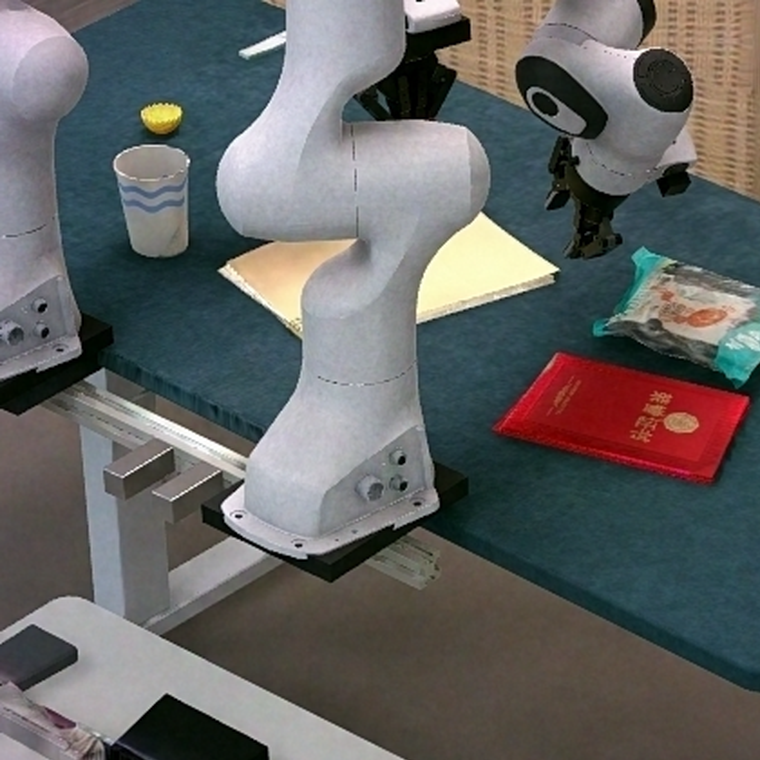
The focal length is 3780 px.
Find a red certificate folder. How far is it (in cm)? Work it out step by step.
Position in the image: (693, 438)
Endpoints: (524, 391), (730, 441)
Size in pixels = √((730 − 524)² + (441 − 391)²) = 212 px
Actual size ≈ 23.0 cm
Depth = focal length × actual size / size in pixels = 3780 × 23.0 / 212 = 410.1 cm
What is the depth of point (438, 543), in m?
5.047
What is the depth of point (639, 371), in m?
3.958
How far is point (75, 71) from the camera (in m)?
3.779
